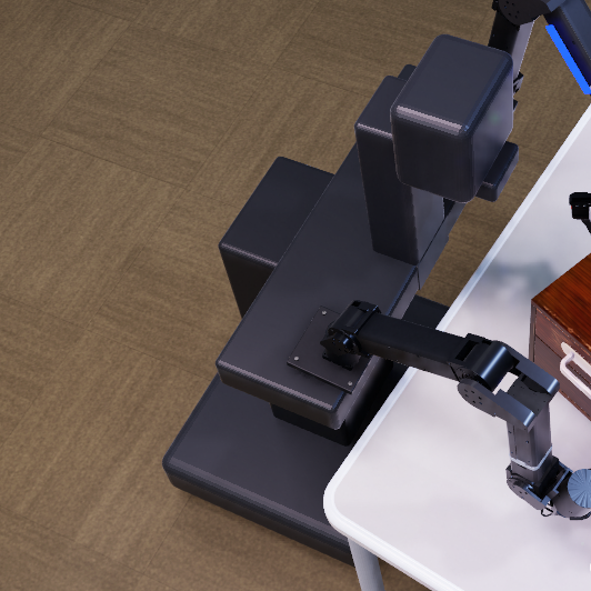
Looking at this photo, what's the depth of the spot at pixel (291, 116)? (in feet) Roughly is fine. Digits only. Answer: 12
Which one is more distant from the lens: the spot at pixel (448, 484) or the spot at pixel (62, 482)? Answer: spot at pixel (62, 482)
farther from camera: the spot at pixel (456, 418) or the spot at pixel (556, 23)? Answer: spot at pixel (456, 418)
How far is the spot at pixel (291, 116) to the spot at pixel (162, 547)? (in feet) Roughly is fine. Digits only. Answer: 4
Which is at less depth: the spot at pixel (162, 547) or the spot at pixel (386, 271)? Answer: spot at pixel (386, 271)
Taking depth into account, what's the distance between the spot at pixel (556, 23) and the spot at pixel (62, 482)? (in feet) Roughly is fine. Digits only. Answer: 6
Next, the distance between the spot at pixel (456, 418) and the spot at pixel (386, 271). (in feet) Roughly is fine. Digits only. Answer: 1
